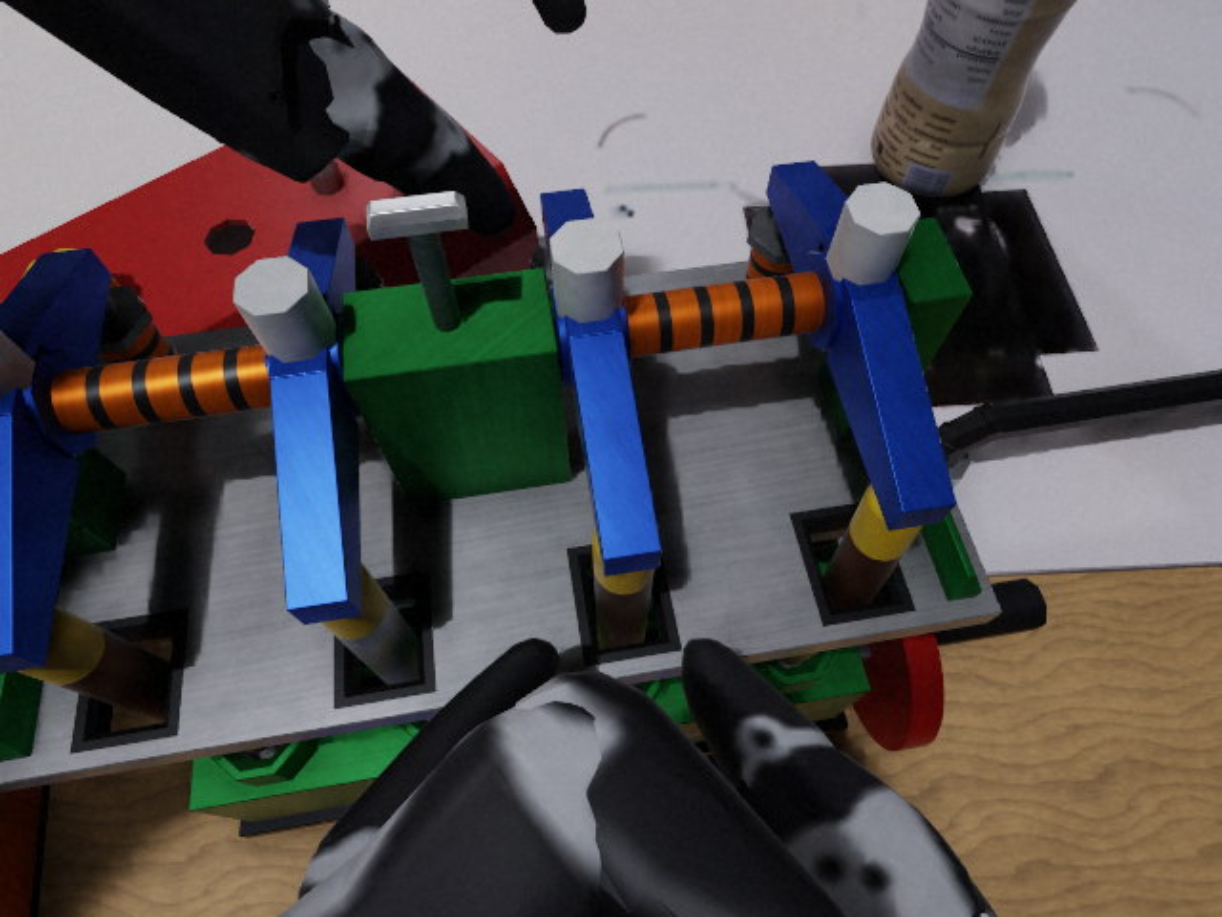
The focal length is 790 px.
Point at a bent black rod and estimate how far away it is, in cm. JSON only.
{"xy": [1137, 396], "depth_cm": 30.1}
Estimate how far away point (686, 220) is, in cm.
40.8
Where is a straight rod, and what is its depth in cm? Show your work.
Position in the image: (96, 673)
Opposite edges: (90, 697), (112, 633)
Size in pixels = √((112 - 90)² + (697 - 633)²) = 68 px
Physical size ≈ 1.3 cm
Distance = focal length × physical size / size in pixels = 790 × 1.3 / 68 = 15.1 cm
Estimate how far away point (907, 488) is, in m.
0.136
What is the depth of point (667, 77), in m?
0.462
